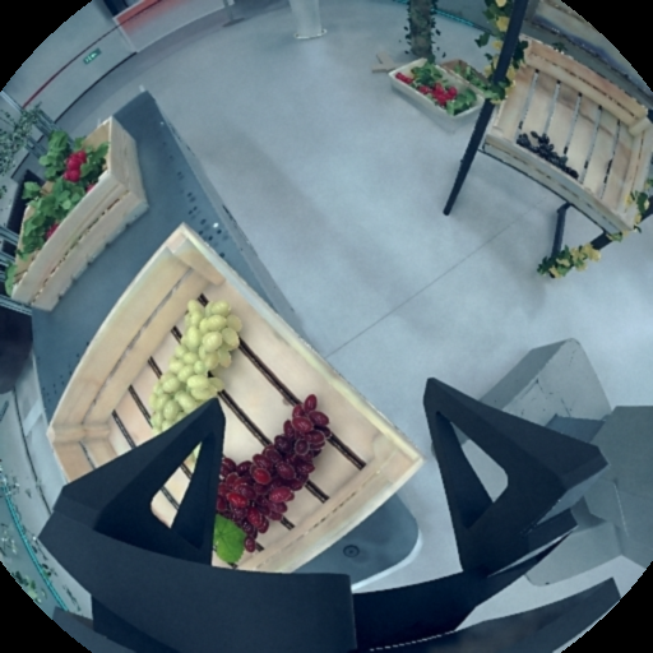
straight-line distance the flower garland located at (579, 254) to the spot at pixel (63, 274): 146.8 cm
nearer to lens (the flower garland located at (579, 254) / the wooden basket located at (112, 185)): the wooden basket
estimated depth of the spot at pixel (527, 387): 53.3 cm
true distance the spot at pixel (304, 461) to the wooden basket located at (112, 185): 61.6 cm
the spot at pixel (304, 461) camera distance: 32.2 cm
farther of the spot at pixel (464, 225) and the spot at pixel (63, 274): the spot at pixel (464, 225)
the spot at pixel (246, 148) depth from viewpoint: 110.6 cm
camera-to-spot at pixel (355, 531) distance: 32.5 cm
